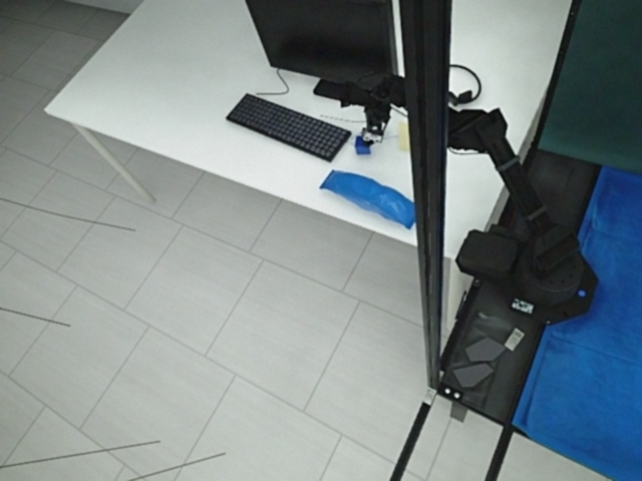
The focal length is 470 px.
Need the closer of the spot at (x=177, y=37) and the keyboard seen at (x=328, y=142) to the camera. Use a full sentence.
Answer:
From the camera's viewpoint, the closer of the spot at (x=177, y=37) and the keyboard seen at (x=328, y=142) is the keyboard seen at (x=328, y=142).
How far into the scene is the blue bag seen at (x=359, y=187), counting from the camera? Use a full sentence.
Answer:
The depth of the blue bag seen at (x=359, y=187) is 1.25 metres.
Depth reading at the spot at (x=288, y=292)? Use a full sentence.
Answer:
From the lens, the spot at (x=288, y=292) is about 2.05 metres away.
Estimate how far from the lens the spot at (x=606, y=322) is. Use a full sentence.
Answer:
From where the picture was taken, the spot at (x=606, y=322) is about 1.03 metres away.
